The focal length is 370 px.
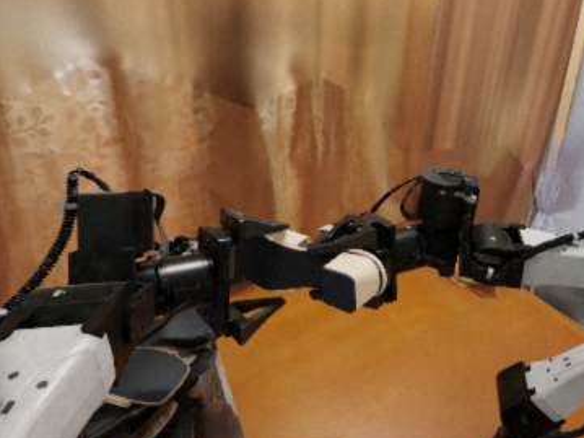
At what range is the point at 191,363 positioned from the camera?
0.63m

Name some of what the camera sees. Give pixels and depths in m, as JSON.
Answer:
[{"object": "cream block heel sandal", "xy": [352, 271], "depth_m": 0.386}]

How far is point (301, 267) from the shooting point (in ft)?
1.50

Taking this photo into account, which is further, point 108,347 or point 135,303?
point 135,303

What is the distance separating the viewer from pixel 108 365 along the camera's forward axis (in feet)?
0.92

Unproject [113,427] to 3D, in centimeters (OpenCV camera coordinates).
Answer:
(-22.0, 27.2, 56.4)

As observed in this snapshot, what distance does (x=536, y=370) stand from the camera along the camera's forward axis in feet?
1.74

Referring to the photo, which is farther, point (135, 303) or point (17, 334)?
point (135, 303)

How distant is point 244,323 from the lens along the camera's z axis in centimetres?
43.9

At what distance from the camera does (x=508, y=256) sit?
1.386 feet

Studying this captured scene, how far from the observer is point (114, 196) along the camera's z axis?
0.34 metres

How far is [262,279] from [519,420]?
1.367ft

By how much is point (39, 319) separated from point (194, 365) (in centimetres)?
36.6

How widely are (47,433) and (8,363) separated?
4.8cm

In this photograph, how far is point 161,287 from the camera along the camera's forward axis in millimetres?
381

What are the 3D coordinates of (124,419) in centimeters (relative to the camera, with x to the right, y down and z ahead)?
(-20.8, 26.5, 57.0)

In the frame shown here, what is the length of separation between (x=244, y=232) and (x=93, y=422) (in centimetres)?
38.2
